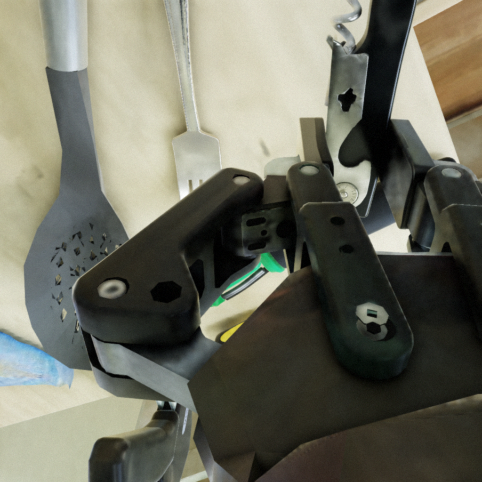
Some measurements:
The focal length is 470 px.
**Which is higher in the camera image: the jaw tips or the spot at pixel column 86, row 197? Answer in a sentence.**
The jaw tips are higher in the camera image.

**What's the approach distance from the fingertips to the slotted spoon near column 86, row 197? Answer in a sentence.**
The axial distance from the jaws to the slotted spoon near column 86, row 197 is 0.063 m.

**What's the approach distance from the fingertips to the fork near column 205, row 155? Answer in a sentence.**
The axial distance from the jaws to the fork near column 205, row 155 is 0.070 m.

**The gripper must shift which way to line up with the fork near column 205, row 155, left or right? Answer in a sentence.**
Aligning the TCP with the fork near column 205, row 155 requires a shift to the left.

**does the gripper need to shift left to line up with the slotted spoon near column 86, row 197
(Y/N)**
Y

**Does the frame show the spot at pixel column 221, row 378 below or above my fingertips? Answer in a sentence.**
In the frame, the spot at pixel column 221, row 378 is below the fingertips.

